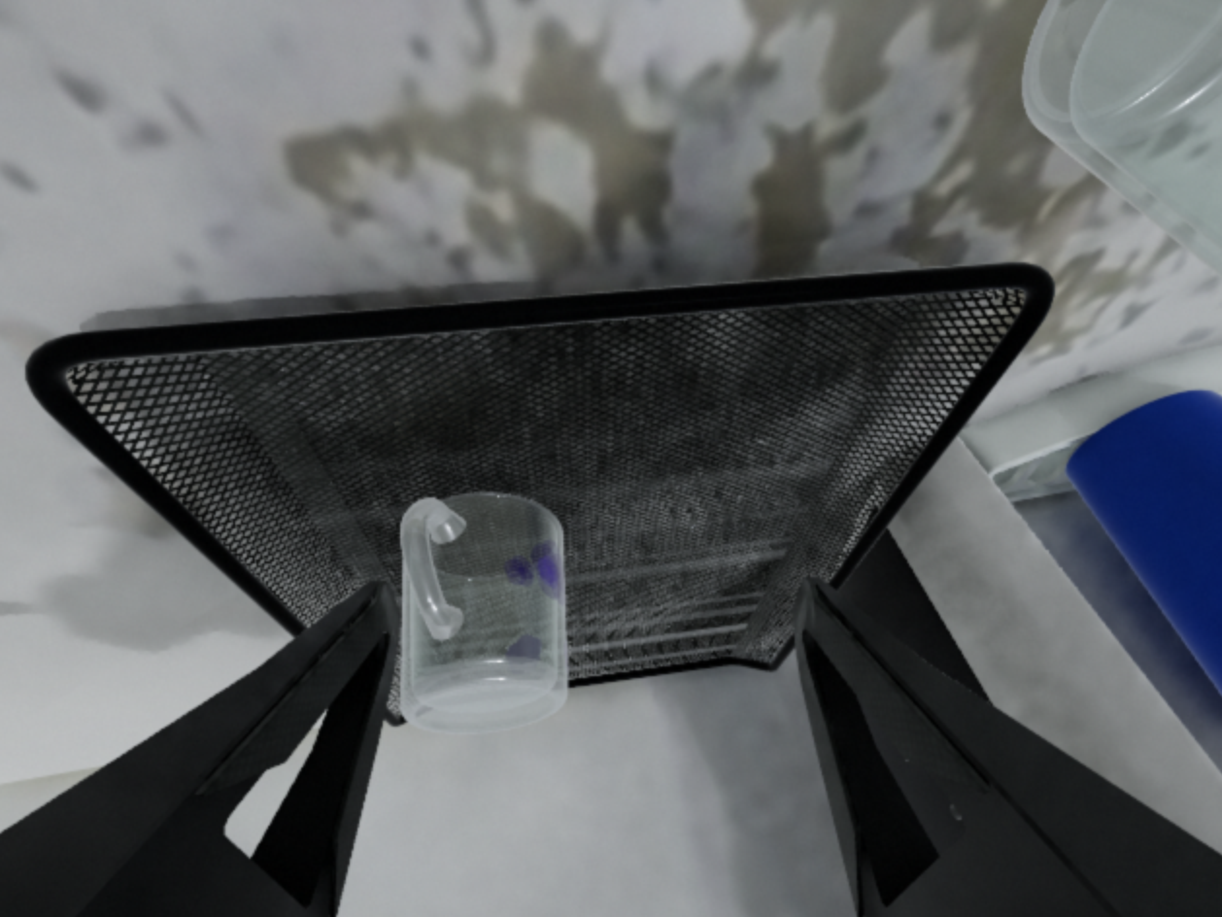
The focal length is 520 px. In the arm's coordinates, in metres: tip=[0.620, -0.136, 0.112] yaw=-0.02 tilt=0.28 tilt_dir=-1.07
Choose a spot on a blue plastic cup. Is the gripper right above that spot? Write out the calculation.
Blue plastic cup: pixel (1160, 467)
Spot straight below the gripper: (561, 363)
Error right in the image ≈ 0.217 m
Error up in the image ≈ -0.030 m
Image right, in the arm's axes = (cos(yaw), sin(yaw)) = (cos(-0.02), sin(-0.02)) = (1.000, -0.020)
Image up, in the arm's axes = (-sin(yaw), cos(yaw)) = (0.020, 1.000)
Move = error right × image right + error up × image up = 0.217 × (1.000, -0.020) + (-0.030) × (0.020, 1.000) = (0.216, -0.034) m
New position = tip + move = (0.620, -0.136) + (0.216, -0.034) = (0.836, -0.170) m
Length of the move = √(0.216² + (-0.034)²) = 0.219 m
Lined up (within 0.02 m)? 0.219 ≥ 0.02, so no
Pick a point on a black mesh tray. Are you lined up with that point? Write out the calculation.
Black mesh tray: pixel (309, 478)
Spot straight below the gripper: (561, 363)
Error right in the image ≈ -0.099 m
Error up in the image ≈ -0.039 m
Image right, in the arm's axes = (cos(yaw), sin(yaw)) = (cos(-0.02), sin(-0.02)) = (1.000, -0.020)
Image up, in the arm's axes = (-sin(yaw), cos(yaw)) = (0.020, 1.000)
Move = error right × image right + error up × image up = -0.099 × (1.000, -0.020) + (-0.039) × (0.020, 1.000) = (-0.100, -0.037) m
New position = tip + move = (0.620, -0.136) + (-0.100, -0.037) = (0.520, -0.173) m
Length of the move = √((-0.100)² + (-0.037)²) = 0.107 m
Lined up (within 0.02 m)? 0.107 ≥ 0.02, so no
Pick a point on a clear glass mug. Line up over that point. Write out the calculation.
Clear glass mug: pixel (469, 618)
Spot straight below the gripper: (561, 363)
Error right in the image ≈ -0.042 m
Error up in the image ≈ -0.060 m
Image right, in the arm's axes = (cos(yaw), sin(yaw)) = (cos(-0.02), sin(-0.02)) = (1.000, -0.020)
Image up, in the arm's axes = (-sin(yaw), cos(yaw)) = (0.020, 1.000)
Move = error right × image right + error up × image up = -0.042 × (1.000, -0.020) + (-0.060) × (0.020, 1.000) = (-0.043, -0.059) m
New position = tip + move = (0.620, -0.136) + (-0.043, -0.059) = (0.577, -0.195) m
Length of the move = √((-0.043)² + (-0.059)²) = 0.073 m
Lined up before moving (within 0.02 m)? 0.073 ≥ 0.02, so no
